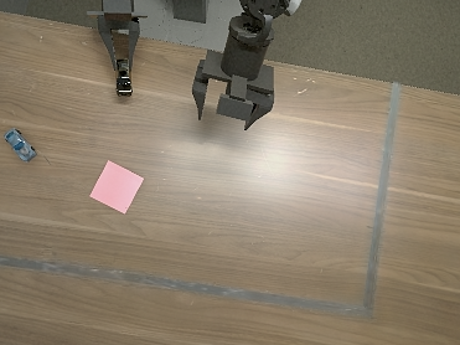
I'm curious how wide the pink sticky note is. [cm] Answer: 7.5
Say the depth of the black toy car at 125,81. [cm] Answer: 73.6
